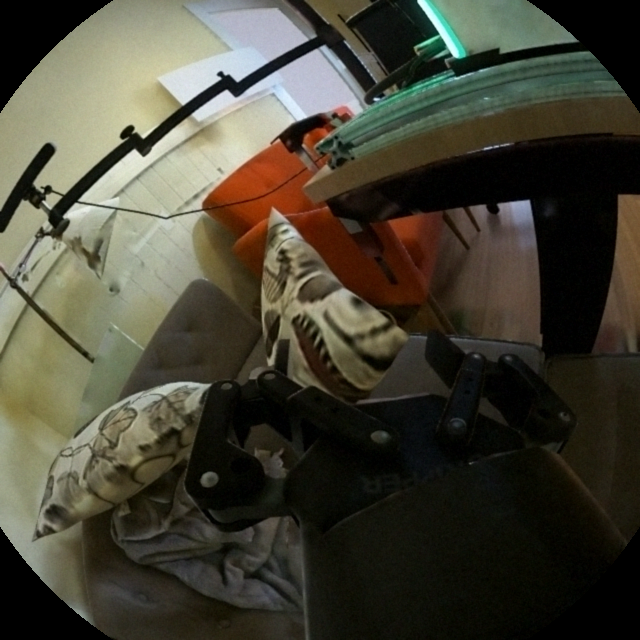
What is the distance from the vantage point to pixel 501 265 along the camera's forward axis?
945 mm

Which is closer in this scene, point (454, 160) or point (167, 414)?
point (454, 160)

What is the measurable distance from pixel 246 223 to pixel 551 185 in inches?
34.66

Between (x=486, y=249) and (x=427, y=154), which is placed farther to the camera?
(x=486, y=249)

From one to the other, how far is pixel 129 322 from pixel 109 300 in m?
0.119

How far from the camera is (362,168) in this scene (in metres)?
0.239

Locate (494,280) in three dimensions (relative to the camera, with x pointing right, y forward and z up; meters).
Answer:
(0.736, 0.930, 0.167)

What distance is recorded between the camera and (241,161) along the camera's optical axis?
3.627 feet

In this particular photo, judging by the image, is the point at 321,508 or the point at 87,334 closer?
the point at 321,508

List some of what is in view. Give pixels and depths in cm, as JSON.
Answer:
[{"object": "leaf patterned pillow", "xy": [81, 480], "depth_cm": 19.6}]

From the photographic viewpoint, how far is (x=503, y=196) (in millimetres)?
184

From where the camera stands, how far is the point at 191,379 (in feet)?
2.367

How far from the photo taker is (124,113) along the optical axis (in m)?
0.665

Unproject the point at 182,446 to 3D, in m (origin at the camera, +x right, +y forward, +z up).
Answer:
(-0.179, 0.283, -0.165)

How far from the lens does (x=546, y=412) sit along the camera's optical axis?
2.75 inches

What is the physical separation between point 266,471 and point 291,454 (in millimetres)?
61

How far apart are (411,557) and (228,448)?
6.2 cm

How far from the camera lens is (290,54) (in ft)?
1.044
